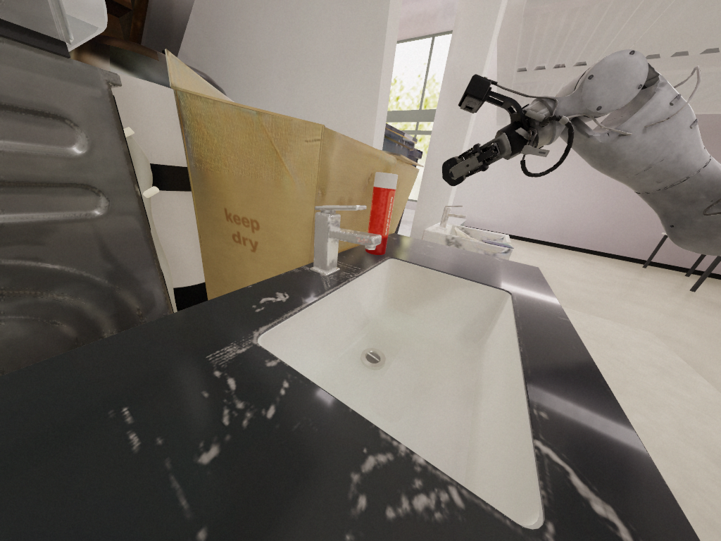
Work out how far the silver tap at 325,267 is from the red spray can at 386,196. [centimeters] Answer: 25.2 cm
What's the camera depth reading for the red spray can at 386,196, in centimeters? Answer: 54.7 cm
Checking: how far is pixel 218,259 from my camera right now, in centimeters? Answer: 73.4 cm
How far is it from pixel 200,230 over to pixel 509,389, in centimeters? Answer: 91.7 cm
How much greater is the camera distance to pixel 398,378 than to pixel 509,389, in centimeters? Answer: 15.2 cm
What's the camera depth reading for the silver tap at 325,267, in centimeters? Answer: 44.5 cm
